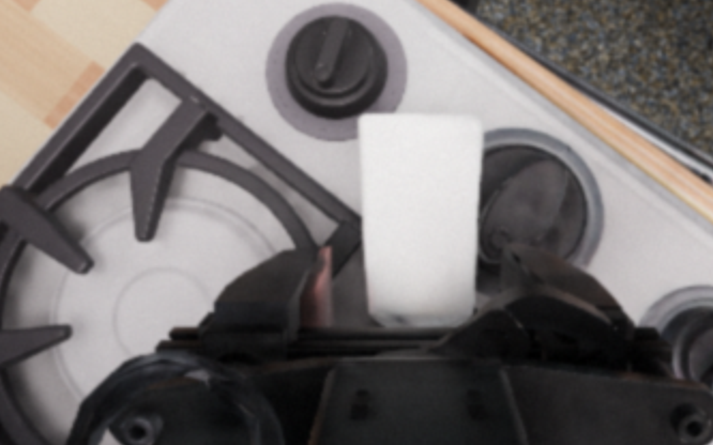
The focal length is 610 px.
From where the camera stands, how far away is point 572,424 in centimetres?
9.7

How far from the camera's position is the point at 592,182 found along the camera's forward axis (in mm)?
202

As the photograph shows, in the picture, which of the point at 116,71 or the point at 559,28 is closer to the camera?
the point at 116,71

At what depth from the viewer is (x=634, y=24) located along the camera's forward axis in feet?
2.483

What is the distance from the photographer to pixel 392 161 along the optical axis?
16.6 cm

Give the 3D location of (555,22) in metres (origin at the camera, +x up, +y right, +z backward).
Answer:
(0.257, 0.257, -0.767)

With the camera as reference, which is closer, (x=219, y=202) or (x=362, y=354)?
(x=362, y=354)

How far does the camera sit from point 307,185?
0.203m

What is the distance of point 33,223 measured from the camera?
200 millimetres

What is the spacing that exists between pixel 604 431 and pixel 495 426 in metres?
0.030

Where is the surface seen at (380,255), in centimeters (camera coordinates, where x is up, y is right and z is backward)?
(-0.9, 0.7, -16.6)

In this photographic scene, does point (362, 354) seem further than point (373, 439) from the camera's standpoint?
Yes

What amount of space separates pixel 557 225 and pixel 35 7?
0.686 feet

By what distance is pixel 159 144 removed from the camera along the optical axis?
19.9cm

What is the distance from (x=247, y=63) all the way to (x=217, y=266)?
7.3cm

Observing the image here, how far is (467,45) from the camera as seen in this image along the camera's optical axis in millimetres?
216

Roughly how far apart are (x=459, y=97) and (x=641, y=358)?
0.406 ft
